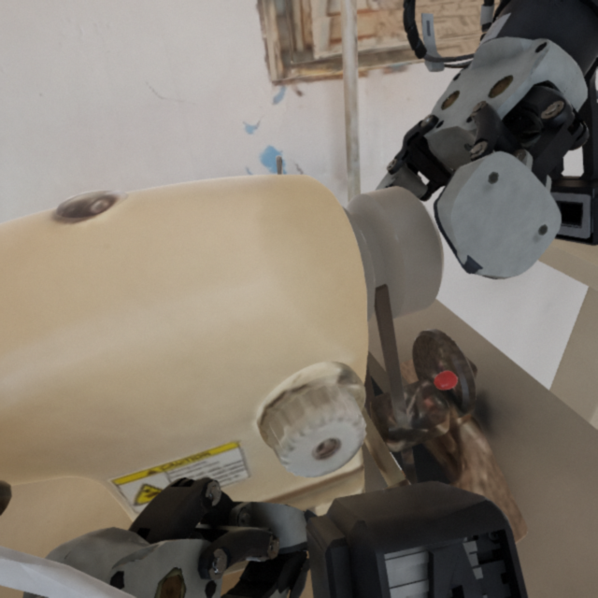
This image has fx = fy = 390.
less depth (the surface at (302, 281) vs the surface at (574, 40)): The surface at (302, 281)
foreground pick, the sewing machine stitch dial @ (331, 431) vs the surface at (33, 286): The surface at (33, 286)
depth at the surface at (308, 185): 7 inches
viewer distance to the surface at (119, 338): 5 inches
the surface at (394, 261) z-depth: 8 inches
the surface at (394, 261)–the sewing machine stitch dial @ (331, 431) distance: 3 inches
